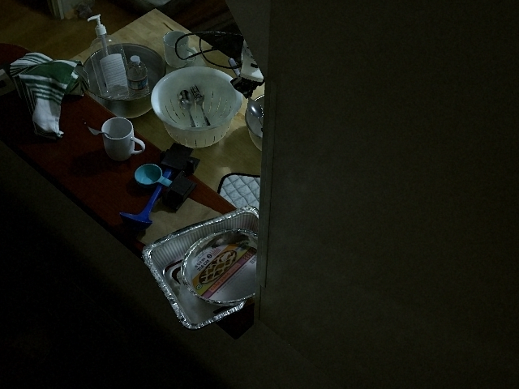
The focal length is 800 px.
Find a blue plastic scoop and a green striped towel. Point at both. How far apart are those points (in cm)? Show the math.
Blue plastic scoop: at (178, 161), depth ≈ 213.1 cm
Green striped towel: at (55, 76), depth ≈ 216.6 cm
Difference across the image ≈ 40.6 cm
Depth difference = 216.6 - 213.1 = 3.5 cm
Total distance = √(difference across the image² + depth difference²) = √(40.6² + 3.5²) = 40.8 cm
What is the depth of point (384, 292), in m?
1.431
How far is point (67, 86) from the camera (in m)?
2.189
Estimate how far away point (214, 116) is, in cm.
248.9
